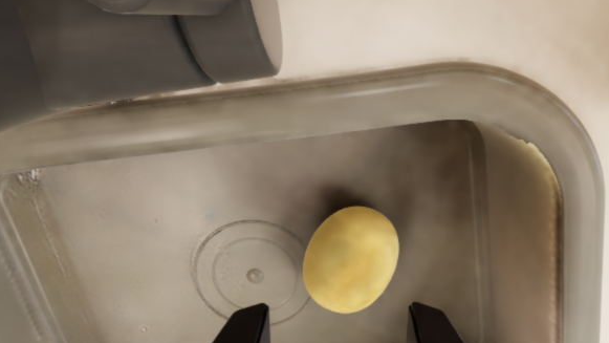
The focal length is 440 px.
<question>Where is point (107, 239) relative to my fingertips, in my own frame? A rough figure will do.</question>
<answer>Left 4 inches, up 0 inches, forward 2 inches.</answer>
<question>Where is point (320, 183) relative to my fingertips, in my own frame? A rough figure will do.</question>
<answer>Left 0 inches, up 1 inch, forward 2 inches.</answer>
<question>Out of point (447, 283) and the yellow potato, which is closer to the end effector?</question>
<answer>The yellow potato.</answer>
